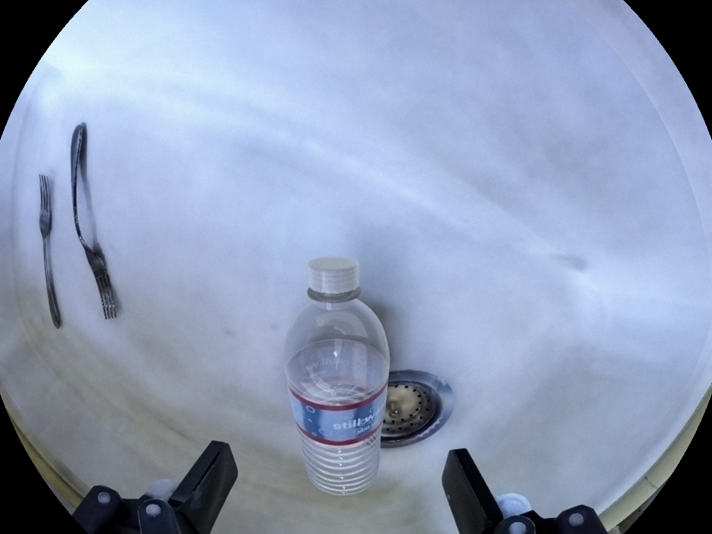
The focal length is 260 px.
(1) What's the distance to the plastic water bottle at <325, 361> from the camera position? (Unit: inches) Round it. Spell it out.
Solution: five inches
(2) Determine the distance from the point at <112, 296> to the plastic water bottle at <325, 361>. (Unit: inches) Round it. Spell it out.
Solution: nine inches
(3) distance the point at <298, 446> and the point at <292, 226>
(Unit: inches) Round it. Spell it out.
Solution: nine inches
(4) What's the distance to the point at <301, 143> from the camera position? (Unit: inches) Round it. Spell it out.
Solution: five inches
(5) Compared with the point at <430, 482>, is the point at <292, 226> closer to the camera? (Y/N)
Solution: Y
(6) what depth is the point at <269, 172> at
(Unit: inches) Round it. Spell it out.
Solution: six inches
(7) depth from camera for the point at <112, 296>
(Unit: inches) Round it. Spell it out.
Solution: seven inches
